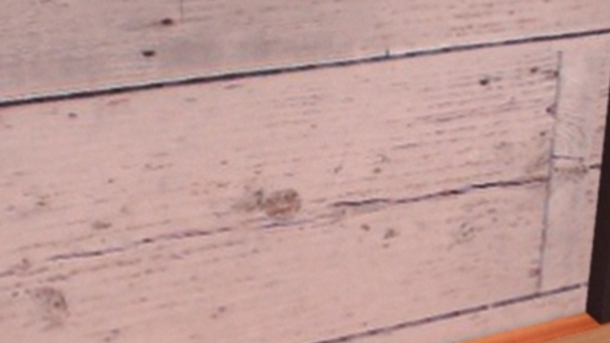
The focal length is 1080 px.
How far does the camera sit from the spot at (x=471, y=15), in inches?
Around 14.1 in.

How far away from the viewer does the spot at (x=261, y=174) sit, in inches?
14.0 in, roughly.

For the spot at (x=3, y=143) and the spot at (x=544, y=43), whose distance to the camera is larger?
The more distant is the spot at (x=544, y=43).

